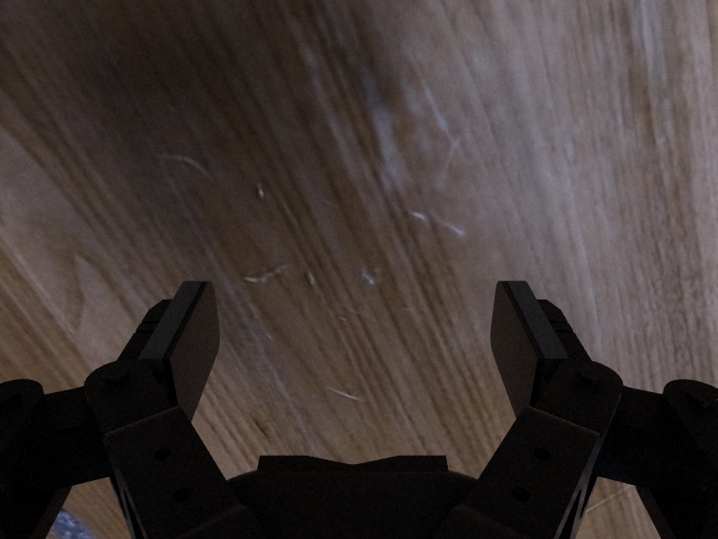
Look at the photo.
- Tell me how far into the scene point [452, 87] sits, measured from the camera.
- The camera is 209mm from point [452, 87].
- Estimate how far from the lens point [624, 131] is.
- 215mm, roughly.
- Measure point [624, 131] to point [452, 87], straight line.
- Close to 68mm.
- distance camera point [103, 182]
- Roughly 228mm from the viewpoint.
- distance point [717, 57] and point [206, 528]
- Roughly 225mm.
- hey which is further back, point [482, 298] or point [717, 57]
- Point [482, 298], it's more distant.
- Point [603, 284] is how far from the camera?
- 245mm from the camera.
